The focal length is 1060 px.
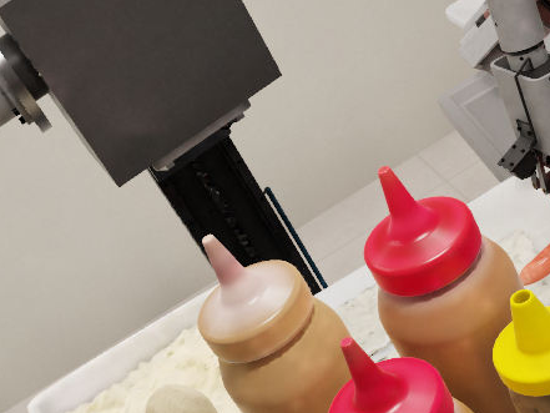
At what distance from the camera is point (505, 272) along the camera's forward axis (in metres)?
0.500

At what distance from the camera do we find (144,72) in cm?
137.6

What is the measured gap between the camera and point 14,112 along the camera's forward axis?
53.39 inches

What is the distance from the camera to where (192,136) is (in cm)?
142.9

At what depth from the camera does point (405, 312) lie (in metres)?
0.497

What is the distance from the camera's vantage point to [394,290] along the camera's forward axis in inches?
19.42

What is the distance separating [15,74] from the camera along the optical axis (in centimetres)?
131.5

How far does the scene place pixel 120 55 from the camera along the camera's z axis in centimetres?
135.7

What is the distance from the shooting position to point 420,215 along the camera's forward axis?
0.491 m
